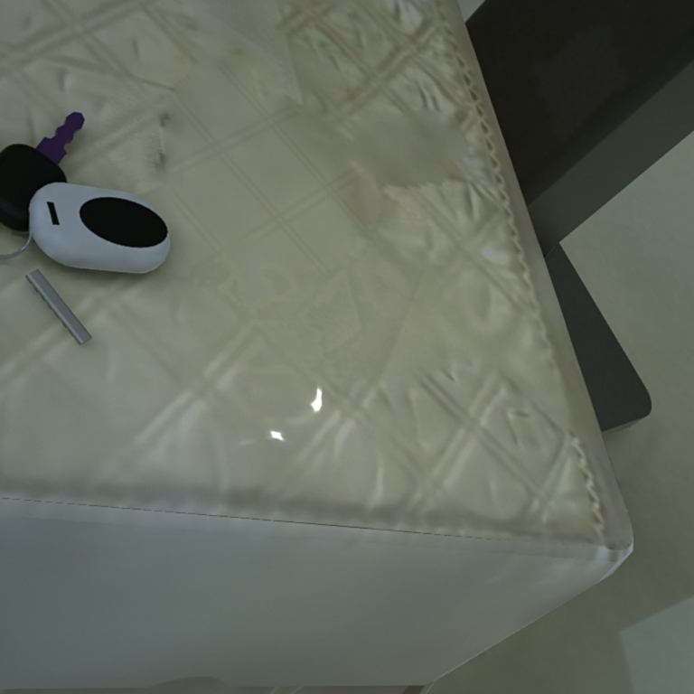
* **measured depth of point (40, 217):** 0.412 m
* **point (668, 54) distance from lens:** 0.853 m
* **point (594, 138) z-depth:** 0.914 m
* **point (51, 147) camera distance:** 0.441 m
